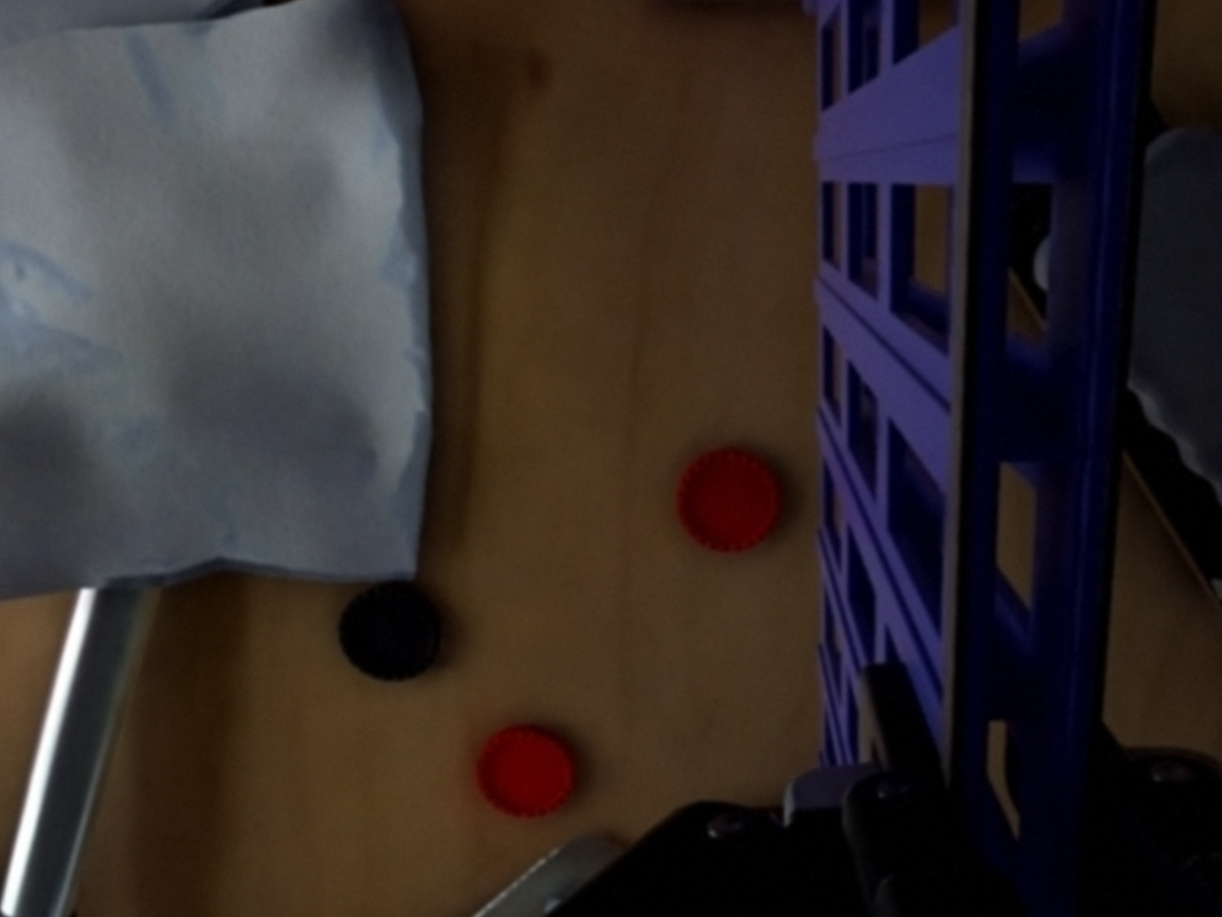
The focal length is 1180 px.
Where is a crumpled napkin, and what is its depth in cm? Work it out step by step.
Location: (80, 183)
Endpoints: (146, 25), (238, 570)
Span in the image = sqrt((238 - 146)**2 + (570 - 25)**2) = 553 px
Actual span ~ 15.0 cm
Distance from the camera = focal length * actual span / span in the image = 1180 * 15.0 / 553 = 32.0 cm
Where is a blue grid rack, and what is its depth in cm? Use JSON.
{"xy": [962, 637], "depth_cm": 12.7}
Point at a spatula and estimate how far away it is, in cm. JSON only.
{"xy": [82, 765], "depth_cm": 35.7}
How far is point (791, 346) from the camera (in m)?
0.361
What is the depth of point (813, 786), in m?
0.140
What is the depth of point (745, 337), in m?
0.359
